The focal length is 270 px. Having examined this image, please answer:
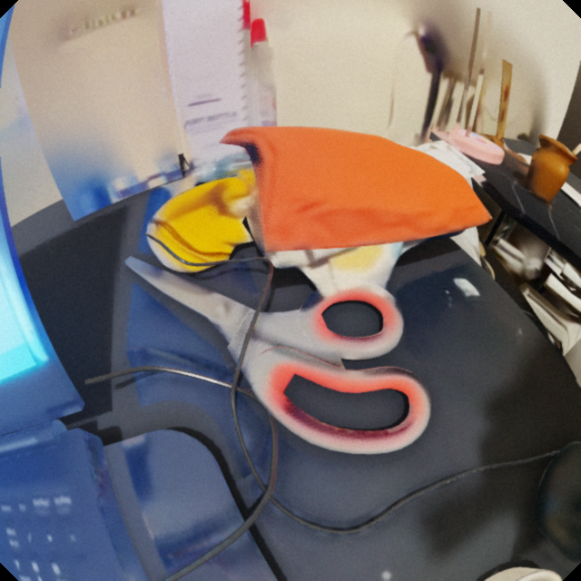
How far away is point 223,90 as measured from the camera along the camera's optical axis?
0.762ft

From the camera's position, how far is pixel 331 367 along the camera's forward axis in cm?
13.1

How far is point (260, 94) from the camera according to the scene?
282 mm

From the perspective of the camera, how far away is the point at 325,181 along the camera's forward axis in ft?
0.528

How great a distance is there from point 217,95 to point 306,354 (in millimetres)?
272

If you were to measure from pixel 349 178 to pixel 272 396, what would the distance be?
0.449 feet

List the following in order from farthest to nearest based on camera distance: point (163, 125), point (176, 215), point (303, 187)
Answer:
point (163, 125) → point (176, 215) → point (303, 187)

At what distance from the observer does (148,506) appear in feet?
0.265

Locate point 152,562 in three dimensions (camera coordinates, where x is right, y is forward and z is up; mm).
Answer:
(-58, 63, -114)

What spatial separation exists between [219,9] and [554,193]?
1.793 feet

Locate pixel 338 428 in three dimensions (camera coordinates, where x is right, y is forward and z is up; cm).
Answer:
(2.2, 11.2, -6.3)

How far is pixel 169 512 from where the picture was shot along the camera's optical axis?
81 millimetres

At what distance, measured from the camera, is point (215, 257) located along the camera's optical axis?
187 millimetres

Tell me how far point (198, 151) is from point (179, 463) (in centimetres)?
29.6

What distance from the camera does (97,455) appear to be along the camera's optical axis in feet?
0.282

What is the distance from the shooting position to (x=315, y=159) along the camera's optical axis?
0.171m

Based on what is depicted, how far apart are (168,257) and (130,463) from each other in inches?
5.50

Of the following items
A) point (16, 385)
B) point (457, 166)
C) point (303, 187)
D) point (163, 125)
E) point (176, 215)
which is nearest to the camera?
point (16, 385)

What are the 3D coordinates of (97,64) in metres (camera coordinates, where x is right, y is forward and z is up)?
(-0.179, 0.146, 0.209)

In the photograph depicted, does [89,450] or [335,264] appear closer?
[89,450]

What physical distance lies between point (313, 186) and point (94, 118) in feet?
0.766

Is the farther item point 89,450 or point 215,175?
point 215,175

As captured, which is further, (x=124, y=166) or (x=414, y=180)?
(x=124, y=166)
